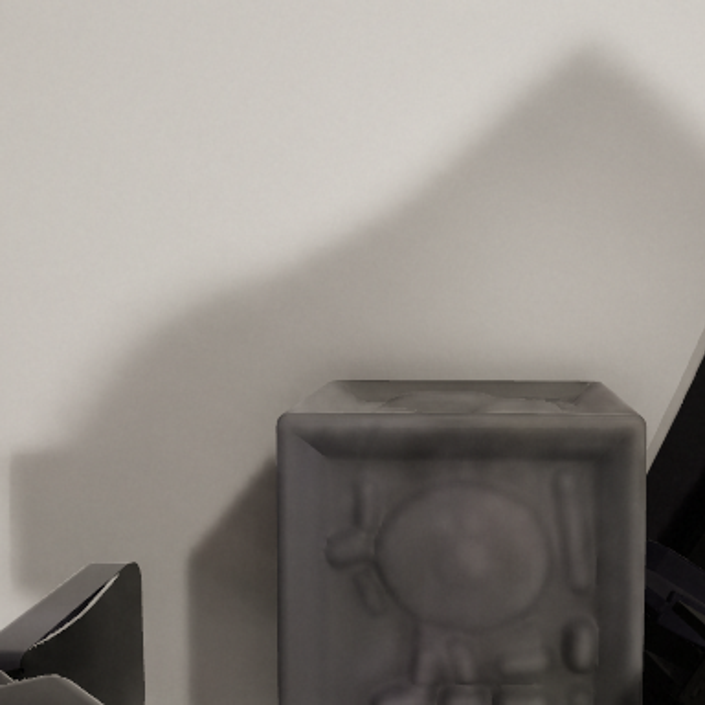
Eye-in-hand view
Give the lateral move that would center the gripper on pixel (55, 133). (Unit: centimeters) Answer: left: 8.0cm
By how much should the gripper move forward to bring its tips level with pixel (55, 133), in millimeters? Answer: 59mm
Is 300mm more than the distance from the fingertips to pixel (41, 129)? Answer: yes
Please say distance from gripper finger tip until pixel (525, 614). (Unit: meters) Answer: 0.012m
